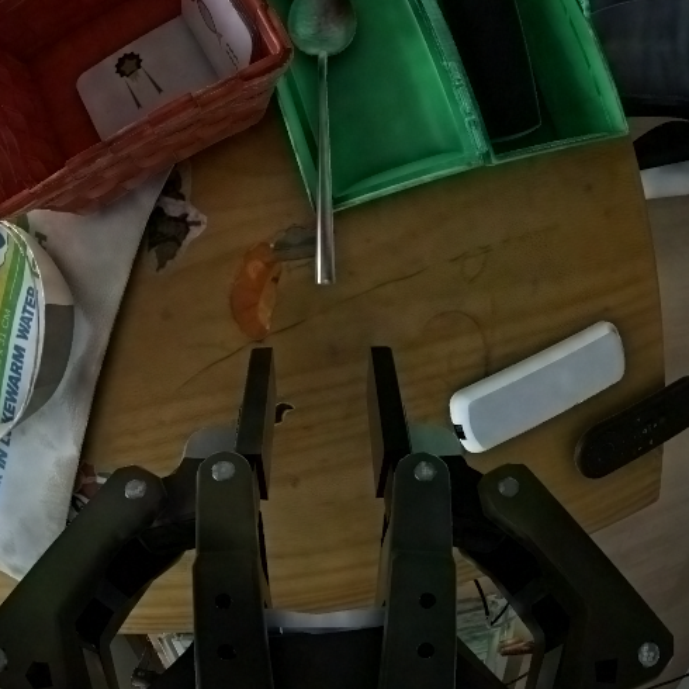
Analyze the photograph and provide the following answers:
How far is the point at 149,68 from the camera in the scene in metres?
0.18

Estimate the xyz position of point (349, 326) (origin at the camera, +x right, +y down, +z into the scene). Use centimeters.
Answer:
(0.3, -0.9, 23.5)

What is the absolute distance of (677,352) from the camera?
4.214 feet

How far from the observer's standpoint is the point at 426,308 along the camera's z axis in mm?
235

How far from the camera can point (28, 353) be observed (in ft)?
0.74

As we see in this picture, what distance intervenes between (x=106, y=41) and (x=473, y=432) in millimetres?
300

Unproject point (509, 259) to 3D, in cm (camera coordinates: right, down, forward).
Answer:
(9.1, -4.5, 23.1)

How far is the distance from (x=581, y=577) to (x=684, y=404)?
255 mm

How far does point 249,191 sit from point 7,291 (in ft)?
0.53

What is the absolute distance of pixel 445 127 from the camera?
18.9 centimetres

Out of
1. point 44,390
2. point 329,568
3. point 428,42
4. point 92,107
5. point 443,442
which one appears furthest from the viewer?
point 329,568

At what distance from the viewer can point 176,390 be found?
0.24 metres

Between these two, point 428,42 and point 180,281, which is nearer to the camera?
point 428,42

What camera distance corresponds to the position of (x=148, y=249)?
0.720 feet

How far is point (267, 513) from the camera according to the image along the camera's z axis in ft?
0.85

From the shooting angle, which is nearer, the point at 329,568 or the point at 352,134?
the point at 352,134

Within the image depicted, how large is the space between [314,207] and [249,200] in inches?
1.82
